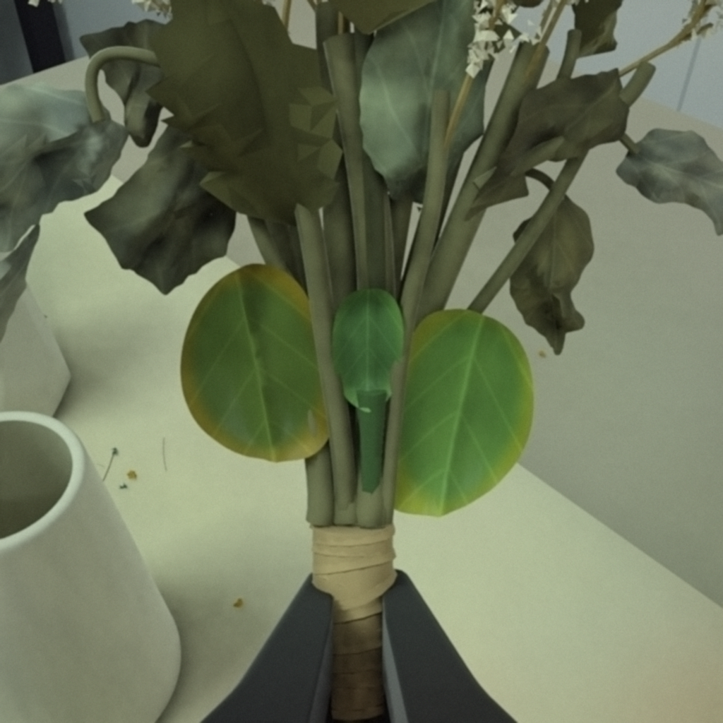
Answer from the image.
**Is the camera closer to point 525,22 than to point 459,472? True or false?**
False.

**Length of the straight line joining point 683,109 and point 68,34? Give it in inches. Digits only.**
50.0

**depth of the white flower bouquet @ 303,327
Give it in inches. Digits only.**
4.0

**Which object has the greater depth, point 68,34 or point 313,437?**
point 68,34

**how much further back is point 683,109 compared to point 431,342
Give it in inches. Digits only.**
25.9

**How much is the distance from point 399,261 to the white flower bouquet @ 303,327? Give it in inches. Digits only.**
0.6

**How far is point 399,261 from me, looking through this camera? Give it in inches. Digits only.**
4.2

**Any idea how far point 459,472 is from point 525,22? Give it in inches. Digits only.**
32.4

